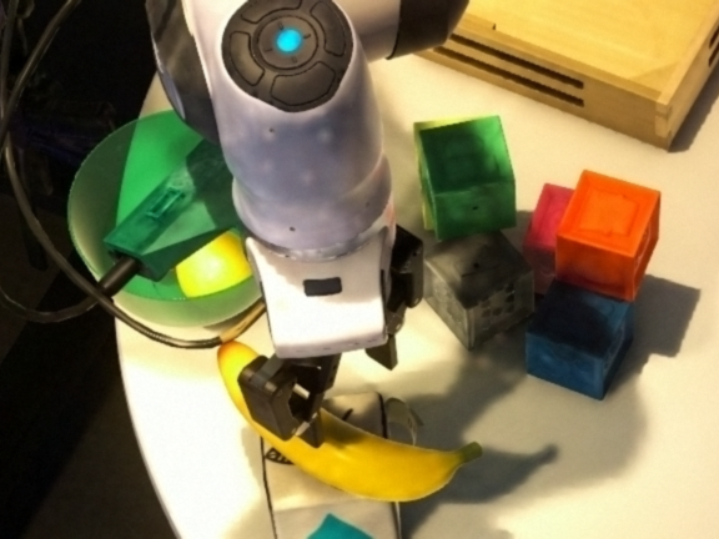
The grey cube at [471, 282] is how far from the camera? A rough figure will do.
About 2.1 metres
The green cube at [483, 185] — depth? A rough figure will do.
About 2.1 metres
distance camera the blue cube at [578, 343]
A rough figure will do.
About 2.1 metres
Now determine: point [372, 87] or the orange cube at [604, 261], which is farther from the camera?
The orange cube at [604, 261]
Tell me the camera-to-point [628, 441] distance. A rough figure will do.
About 2.1 metres
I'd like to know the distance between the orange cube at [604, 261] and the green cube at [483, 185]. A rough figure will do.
About 0.1 metres
